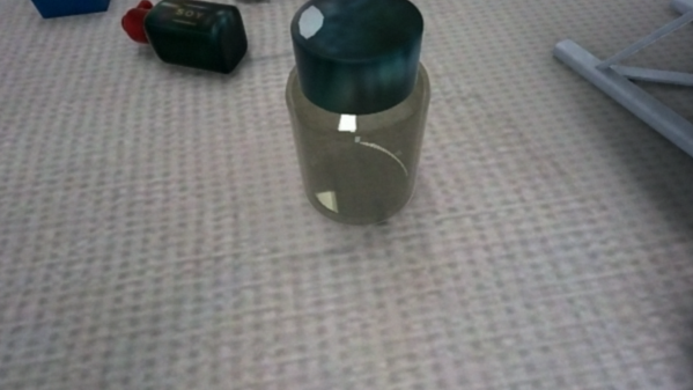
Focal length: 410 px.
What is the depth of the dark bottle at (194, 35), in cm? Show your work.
Actual size ~ 5.3 cm
Endpoints: (189, 68), (201, 0)
Size in pixels = sqrt((201 - 189)**2 + (68 - 0)**2) = 69 px
Distance from the camera = focal length * actual size / size in pixels = 410 * 5.3 / 69 = 31.5 cm
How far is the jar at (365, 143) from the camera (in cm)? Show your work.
Actual size ~ 6.9 cm
Endpoints: (295, 146), (423, 142)
Size in pixels = sqrt((423 - 295)**2 + (146 - 142)**2) = 128 px
Distance from the camera = focal length * actual size / size in pixels = 410 * 6.9 / 128 = 22.1 cm
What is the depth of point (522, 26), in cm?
36.8
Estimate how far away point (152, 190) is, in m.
0.28
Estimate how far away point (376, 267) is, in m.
0.24
